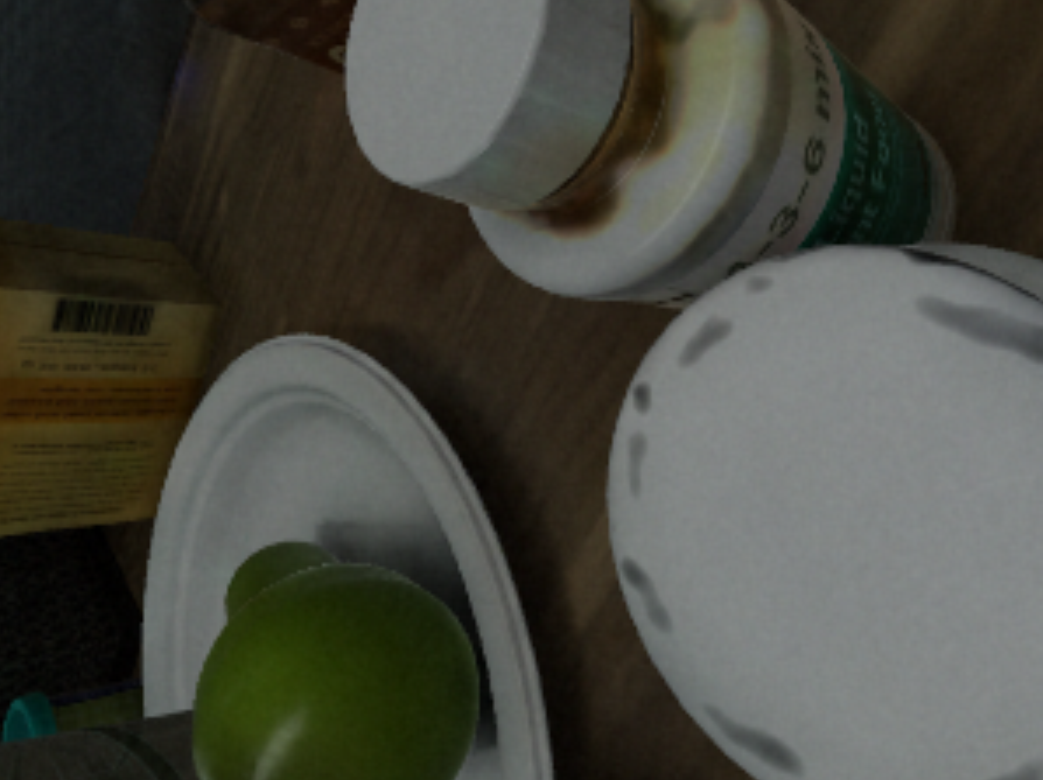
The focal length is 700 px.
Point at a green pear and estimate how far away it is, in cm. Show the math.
Pixel: (344, 704)
Opposite edges: (196, 682), (479, 682)
Size in the image = 479 - 196 = 283 px
Actual size ≈ 6.1 cm
Depth = focal length × actual size / size in the image = 700 × 6.1 / 283 = 15.1 cm
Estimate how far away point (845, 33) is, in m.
0.134
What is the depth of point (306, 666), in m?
0.142
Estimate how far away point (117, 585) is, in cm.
34.4
